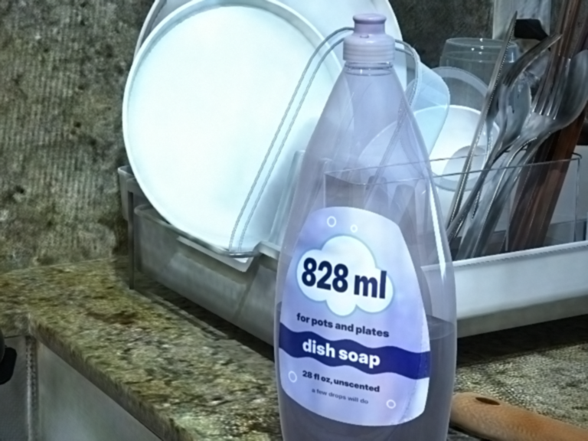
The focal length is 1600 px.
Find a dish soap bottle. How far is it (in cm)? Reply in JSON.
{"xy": [383, 310], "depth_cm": 91.5}
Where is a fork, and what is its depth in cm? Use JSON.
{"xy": [529, 55], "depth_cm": 109.5}
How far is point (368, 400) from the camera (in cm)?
93.1
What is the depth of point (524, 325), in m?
1.270
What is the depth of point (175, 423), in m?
1.057
